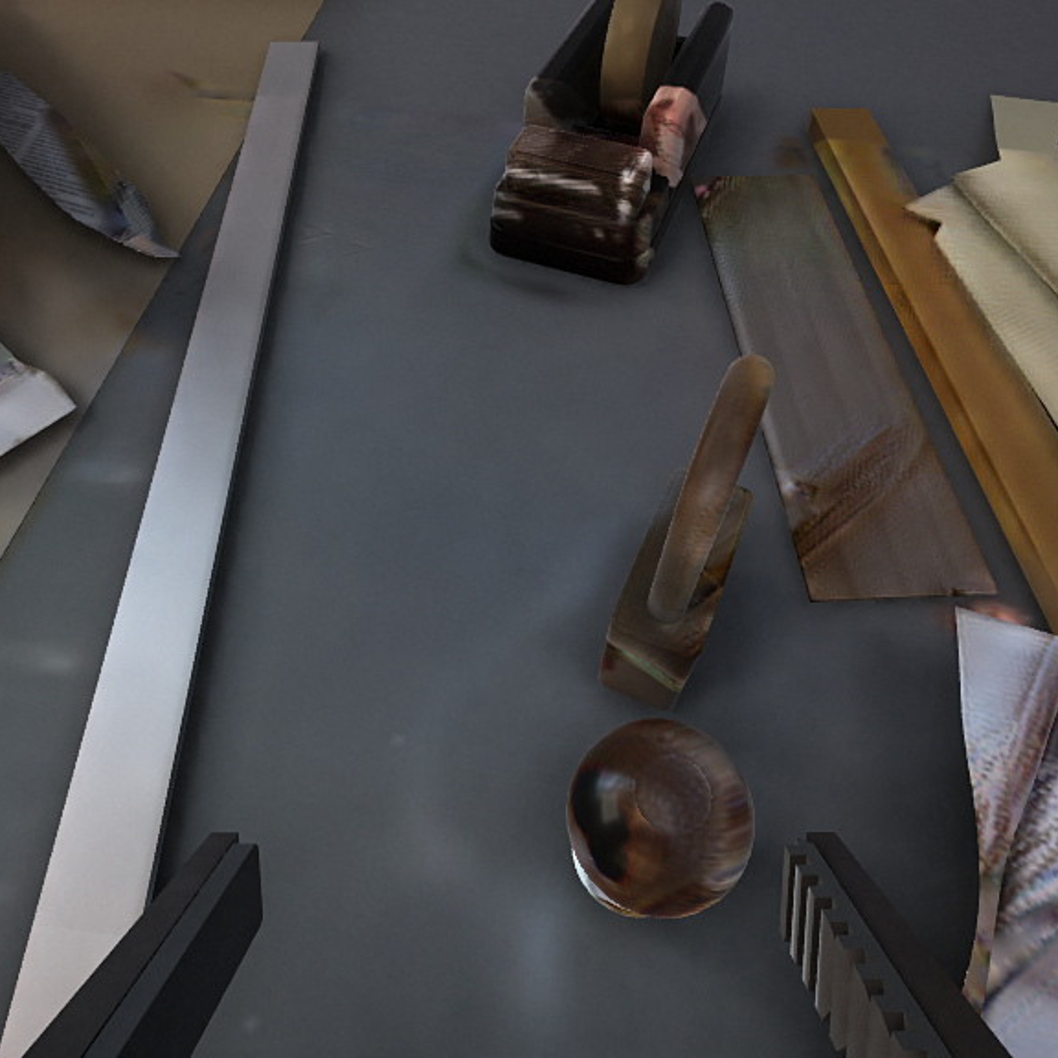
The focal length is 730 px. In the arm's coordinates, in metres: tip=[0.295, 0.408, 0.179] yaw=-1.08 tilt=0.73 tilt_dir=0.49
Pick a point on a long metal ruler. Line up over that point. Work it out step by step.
Long metal ruler: pixel (135, 731)
Going straight down, the gripper lands at: (525, 929)
Error right in the image ≈ -0.102 m
Error up in the image ≈ 0.044 m
Image right, in the arm's axes = (cos(yaw), sin(yaw)) = (cos(-1.08), sin(-1.08)) = (0.471, -0.882)
Image up, in the arm's axes = (-sin(yaw), cos(yaw)) = (0.882, 0.471)
Move = error right * image right + error up * image up = -0.102 * (0.471, -0.882) + 0.044 * (0.882, 0.471) = (-0.009, 0.111) m
Target = tip + move = (0.295, 0.408) + (-0.009, 0.111) = (0.286, 0.519) m
Distance to move = sqrt((-0.009)^2 + 0.111^2) = 0.111 m
Lined up to begin with (within 0.02 m)? 0.111 >= 0.02, so no
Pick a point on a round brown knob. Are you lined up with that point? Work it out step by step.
Round brown knob: pixel (656, 831)
Going straight down, the gripper lands at: (525, 929)
Error right in the image ≈ 0.022 m
Error up in the image ≈ 0.012 m
Image right, in the arm's axes = (cos(yaw), sin(yaw)) = (cos(-1.08), sin(-1.08)) = (0.471, -0.882)
Image up, in the arm's axes = (-sin(yaw), cos(yaw)) = (0.882, 0.471)
Move = error right * image right + error up * image up = 0.022 * (0.471, -0.882) + 0.012 * (0.882, 0.471) = (0.021, -0.014) m
Target = tip + move = (0.295, 0.408) + (0.021, -0.014) = (0.316, 0.394) m
Distance to move = sqrt(0.021^2 + (-0.014)^2) = 0.025 m
Lined up (within 0.02 m)? 0.025 >= 0.02, so no
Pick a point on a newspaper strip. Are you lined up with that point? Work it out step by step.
Newspaper strip: pixel (79, 190)
Going straight down, the gripper lands at: (525, 929)
Error right in the image ≈ -0.192 m
Error up in the image ≈ 0.274 m
Image right, in the arm's axes = (cos(yaw), sin(yaw)) = (cos(-1.08), sin(-1.08)) = (0.471, -0.882)
Image up, in the arm's axes = (-sin(yaw), cos(yaw)) = (0.882, 0.471)
Move = error right * image right + error up * image up = -0.192 * (0.471, -0.882) + 0.274 * (0.882, 0.471) = (0.151, 0.298) m
Target = tip + move = (0.295, 0.408) + (0.151, 0.298) = (0.446, 0.706) m
Distance to move = sqrt(0.151^2 + 0.298^2) = 0.334 m
Lined up (within 0.02 m)? 0.334 >= 0.02, so no
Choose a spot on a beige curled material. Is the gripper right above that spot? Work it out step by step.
Beige curled material: pixel (1031, 245)
Going straight down, the gripper lands at: (525, 929)
Error right in the image ≈ 0.188 m
Error up in the image ≈ 0.225 m
Image right, in the arm's axes = (cos(yaw), sin(yaw)) = (cos(-1.08), sin(-1.08)) = (0.471, -0.882)
Image up, in the arm's axes = (-sin(yaw), cos(yaw)) = (0.882, 0.471)
Move = error right * image right + error up * image up = 0.188 * (0.471, -0.882) + 0.225 * (0.882, 0.471) = (0.287, -0.060) m
Target = tip + move = (0.295, 0.408) + (0.287, -0.060) = (0.582, 0.348) m
Distance to move = sqrt(0.287^2 + (-0.060)^2) = 0.293 m
Lined up (within 0.02 m)? 0.293 >= 0.02, so no
